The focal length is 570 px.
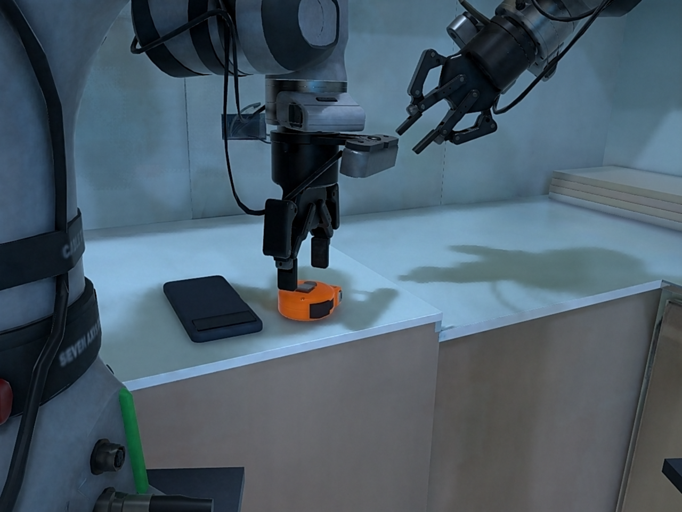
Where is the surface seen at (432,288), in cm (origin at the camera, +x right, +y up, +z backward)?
(13.7, -4.8, -85.1)

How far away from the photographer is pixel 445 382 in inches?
31.12

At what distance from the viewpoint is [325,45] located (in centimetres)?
52.2

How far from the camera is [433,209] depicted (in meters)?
1.35

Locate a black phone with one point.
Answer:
[212,301]

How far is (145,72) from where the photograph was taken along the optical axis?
3.248ft

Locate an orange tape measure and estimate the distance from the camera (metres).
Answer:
[307, 305], 0.654 metres

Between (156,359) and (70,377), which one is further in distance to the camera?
(156,359)

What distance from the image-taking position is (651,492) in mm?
1034

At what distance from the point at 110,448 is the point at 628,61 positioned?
1.65 meters

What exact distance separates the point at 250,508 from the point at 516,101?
0.54m

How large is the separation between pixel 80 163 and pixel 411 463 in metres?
0.73

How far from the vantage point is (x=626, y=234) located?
1.18 meters

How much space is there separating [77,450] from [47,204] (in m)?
0.12

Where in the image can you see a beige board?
(622,195)

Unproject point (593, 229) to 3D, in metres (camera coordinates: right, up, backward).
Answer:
(0.537, 0.057, -1.213)

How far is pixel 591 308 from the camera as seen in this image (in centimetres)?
90.5

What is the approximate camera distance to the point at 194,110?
1.05 m

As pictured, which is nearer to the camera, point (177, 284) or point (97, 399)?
point (97, 399)

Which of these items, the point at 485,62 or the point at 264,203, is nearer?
the point at 485,62
